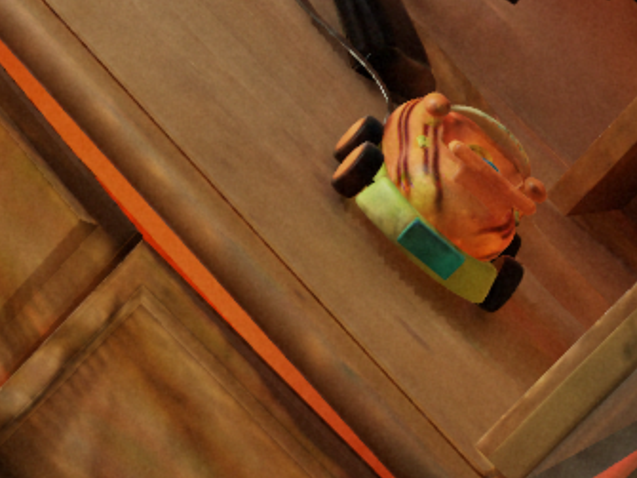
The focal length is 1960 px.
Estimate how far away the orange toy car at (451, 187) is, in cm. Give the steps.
Actual span: about 9.8 cm
Opposite edges: (367, 114), (519, 247)
Span in the image = sqrt((519 - 367)^2 + (247 - 114)^2) = 202 px
Depth = focal length * actual span / span in the image = 1960 * 9.8 / 202 = 95.1 cm
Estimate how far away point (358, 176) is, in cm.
89.2
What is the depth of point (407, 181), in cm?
87.6
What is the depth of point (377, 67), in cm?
111.7
